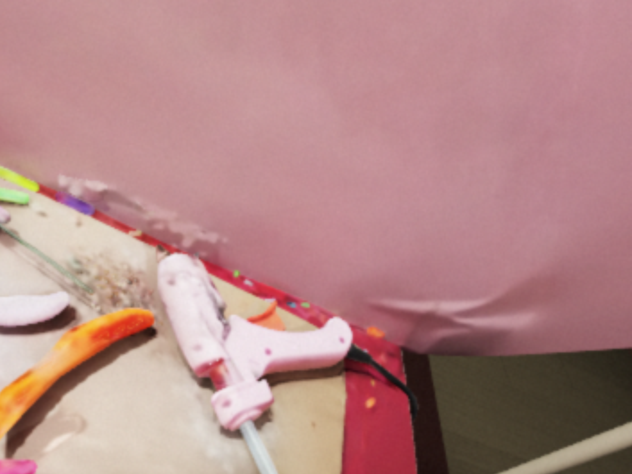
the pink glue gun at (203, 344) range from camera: 0.208 m
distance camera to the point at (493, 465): 1.294 m
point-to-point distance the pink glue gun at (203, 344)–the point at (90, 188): 0.136 m
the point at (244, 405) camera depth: 0.199 m
